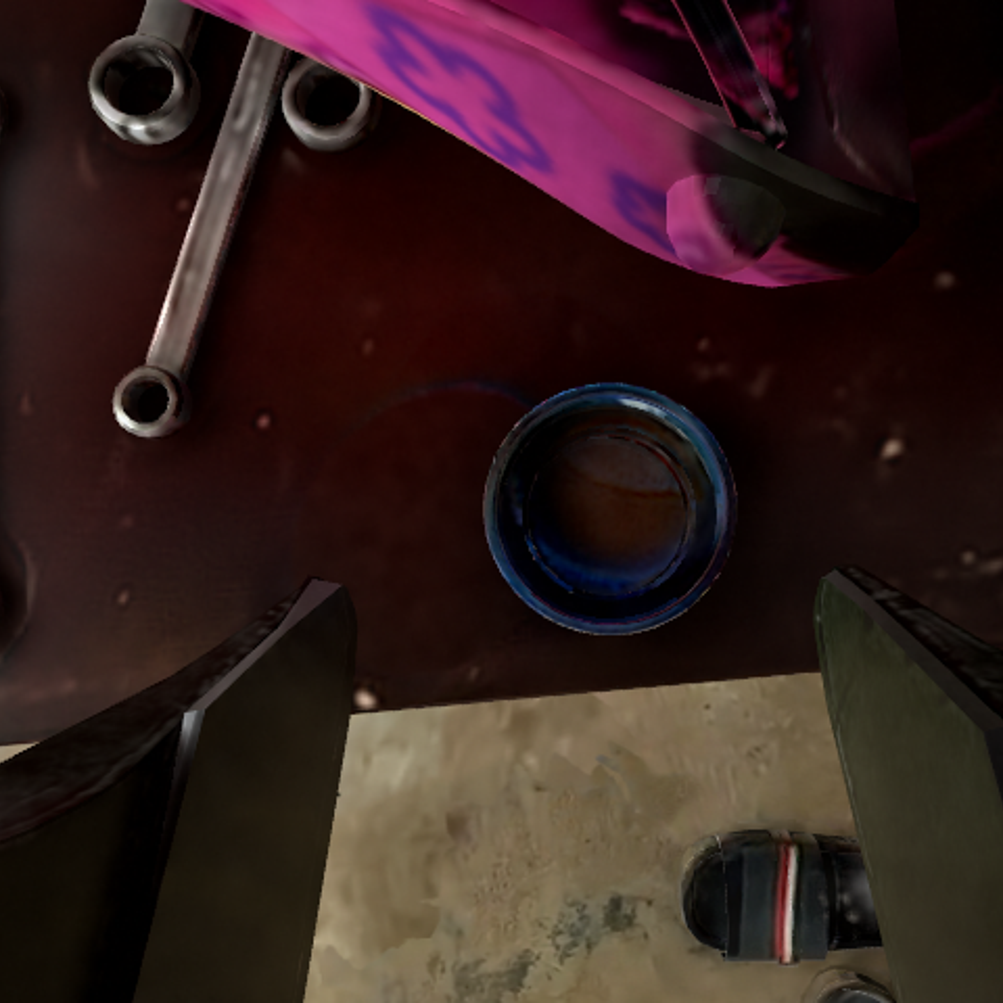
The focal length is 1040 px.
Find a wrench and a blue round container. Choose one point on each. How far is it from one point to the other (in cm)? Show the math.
Wrench: pixel (341, 134), depth ≈ 19.3 cm
Blue round container: pixel (615, 542), depth ≈ 18.7 cm
Gap across the image ≈ 9.0 cm
Depth gap = 19.3 - 18.7 = 0.6 cm
Total distance = √(gap across the image² + depth gap²) = √(9.0² + 0.6²) = 9.0 cm
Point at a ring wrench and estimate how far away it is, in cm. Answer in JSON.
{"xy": [214, 226], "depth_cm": 19.4}
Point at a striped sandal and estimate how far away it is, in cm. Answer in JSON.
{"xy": [815, 912], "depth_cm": 85.7}
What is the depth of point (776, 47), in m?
0.172
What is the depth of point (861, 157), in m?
0.147
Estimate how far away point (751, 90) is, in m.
0.137
